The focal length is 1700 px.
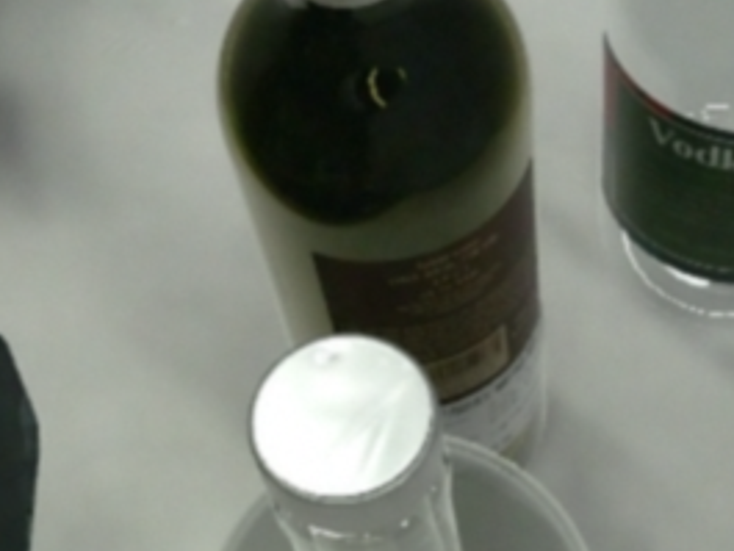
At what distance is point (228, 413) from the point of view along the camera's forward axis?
0.56 metres

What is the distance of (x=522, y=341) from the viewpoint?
0.47 m

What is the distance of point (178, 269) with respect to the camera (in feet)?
1.95

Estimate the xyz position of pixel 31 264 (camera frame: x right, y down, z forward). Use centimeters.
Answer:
(-11.7, -0.4, 60.3)

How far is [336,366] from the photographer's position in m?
0.29

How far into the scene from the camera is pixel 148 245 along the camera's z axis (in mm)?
602

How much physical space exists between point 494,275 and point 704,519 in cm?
14.8

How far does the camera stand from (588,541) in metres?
0.53

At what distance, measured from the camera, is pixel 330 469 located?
0.936ft

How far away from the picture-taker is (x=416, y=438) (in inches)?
11.28

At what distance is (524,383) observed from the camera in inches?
19.14

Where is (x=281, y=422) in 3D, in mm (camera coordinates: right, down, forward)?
(-15, 25, 291)

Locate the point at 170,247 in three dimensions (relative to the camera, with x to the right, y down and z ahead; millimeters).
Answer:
(-69, -9, 600)
